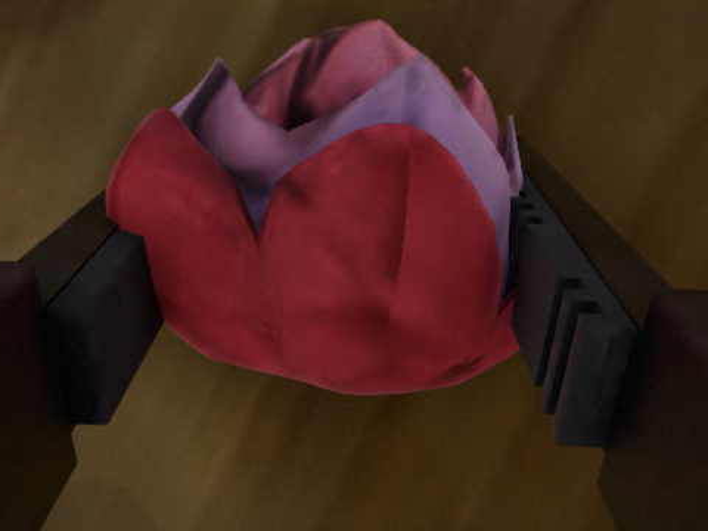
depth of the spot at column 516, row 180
Somewhere near 7.3 cm.
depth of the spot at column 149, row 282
Somewhere near 6.1 cm.
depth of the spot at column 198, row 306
Somewhere near 6.1 cm.
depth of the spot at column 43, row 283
Somewhere near 4.9 cm.
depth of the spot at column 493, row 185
Somewhere near 6.9 cm.
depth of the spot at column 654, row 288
Somewhere near 5.3 cm.
